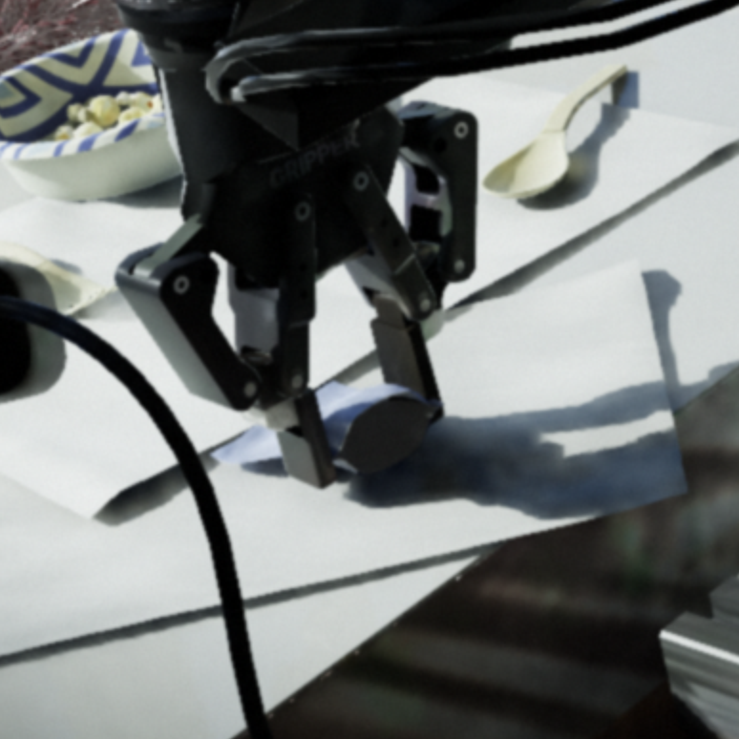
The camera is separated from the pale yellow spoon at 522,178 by 114cm.
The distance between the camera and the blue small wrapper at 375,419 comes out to 97cm.
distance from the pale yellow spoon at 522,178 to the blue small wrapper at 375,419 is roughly 21cm
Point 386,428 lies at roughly 96cm from the camera.
